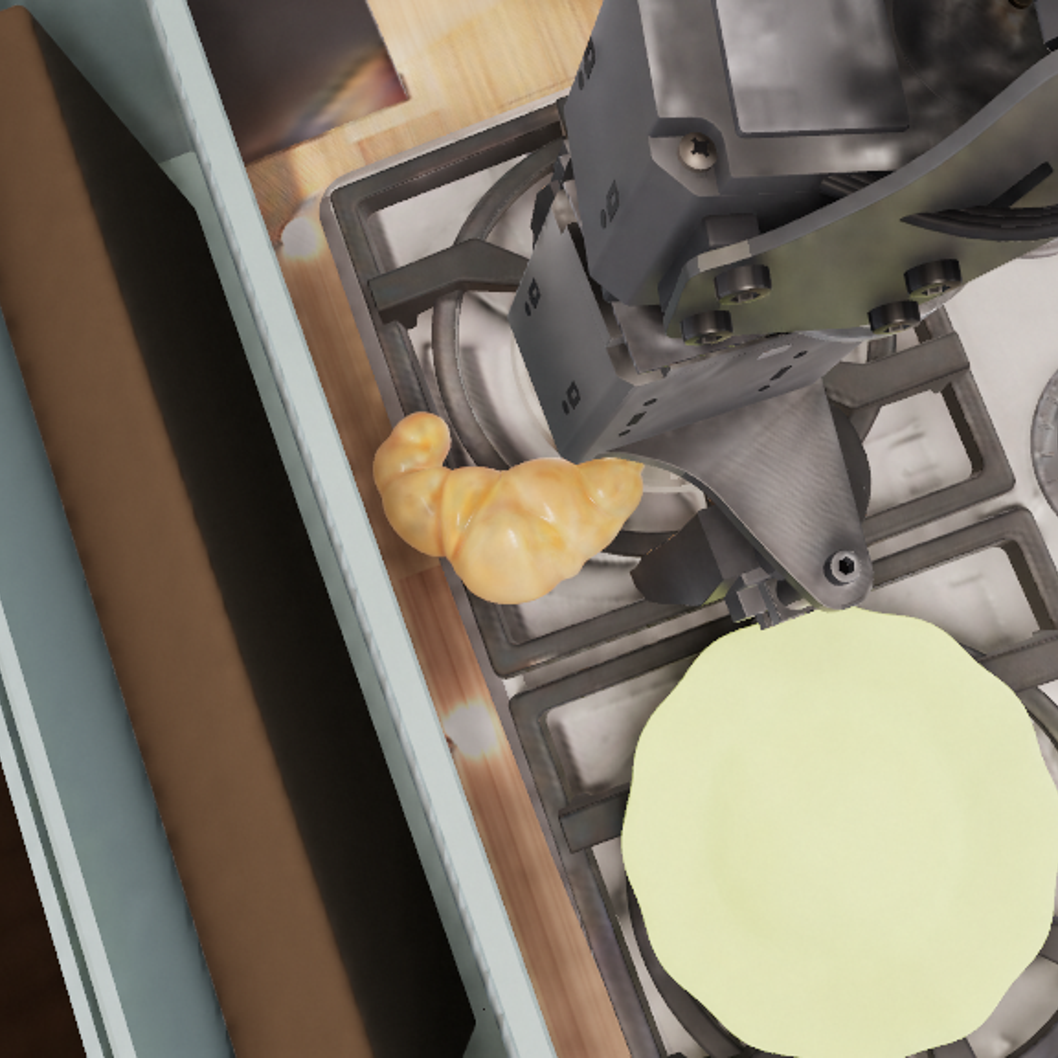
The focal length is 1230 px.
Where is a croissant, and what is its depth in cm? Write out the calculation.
Position in the image: (495, 513)
Opposite edges: (376, 487), (609, 542)
Apparent size = √((609 − 376)² + (542 − 487)²) = 239 px
Real size ≈ 5.6 cm
Distance = focal length × real size / apparent size = 1230 × 5.6 / 239 = 28.8 cm
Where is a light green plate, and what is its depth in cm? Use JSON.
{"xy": [910, 884], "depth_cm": 27.9}
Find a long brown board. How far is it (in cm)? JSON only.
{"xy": [225, 755], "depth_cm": 18.9}
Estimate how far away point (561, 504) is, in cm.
27.7
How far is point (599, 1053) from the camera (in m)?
0.311
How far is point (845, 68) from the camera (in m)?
0.121
